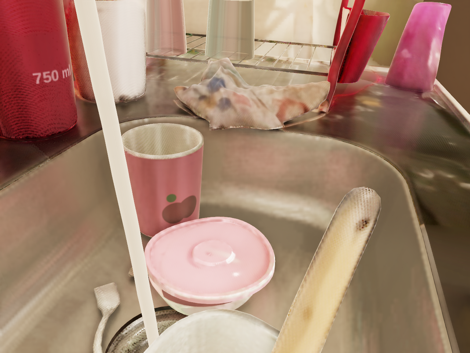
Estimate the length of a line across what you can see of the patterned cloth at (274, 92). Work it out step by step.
Real span ≈ 18.2 cm
Edges: (175, 94), (328, 92)
Apparent span = √((328 − 175)² + (94 − 92)²) = 153 px
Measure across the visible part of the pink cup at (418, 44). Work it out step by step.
Real span ≈ 6.4 cm
Edges: (399, 39), (440, 51)
Apparent span = √((440 − 399)² + (51 − 39)²) = 43 px
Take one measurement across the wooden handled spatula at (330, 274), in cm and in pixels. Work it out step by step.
Real span ≈ 1.9 cm
Edges: (309, 265), (349, 283)
Apparent span = √((349 − 309)² + (283 − 265)²) = 44 px
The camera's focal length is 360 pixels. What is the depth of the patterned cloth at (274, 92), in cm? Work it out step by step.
Distance from the camera = focal length × real span / apparent span = 360 × 18.2 / 153 = 42.8 cm
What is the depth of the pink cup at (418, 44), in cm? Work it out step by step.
Distance from the camera = focal length × real span / apparent span = 360 × 6.4 / 43 = 53.6 cm
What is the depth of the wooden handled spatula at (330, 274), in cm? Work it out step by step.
Distance from the camera = focal length × real span / apparent span = 360 × 1.9 / 44 = 15.5 cm
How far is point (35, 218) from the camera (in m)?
0.309
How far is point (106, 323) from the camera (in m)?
0.295
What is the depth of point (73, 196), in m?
0.353
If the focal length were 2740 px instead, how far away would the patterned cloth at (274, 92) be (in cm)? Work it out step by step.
Distance from the camera = focal length × real span / apparent span = 2740 × 18.2 / 153 = 325.9 cm
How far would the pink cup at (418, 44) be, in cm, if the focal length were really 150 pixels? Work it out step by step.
Distance from the camera = focal length × real span / apparent span = 150 × 6.4 / 43 = 22.3 cm
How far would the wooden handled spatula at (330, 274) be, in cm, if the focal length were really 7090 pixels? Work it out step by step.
Distance from the camera = focal length × real span / apparent span = 7090 × 1.9 / 44 = 306.2 cm
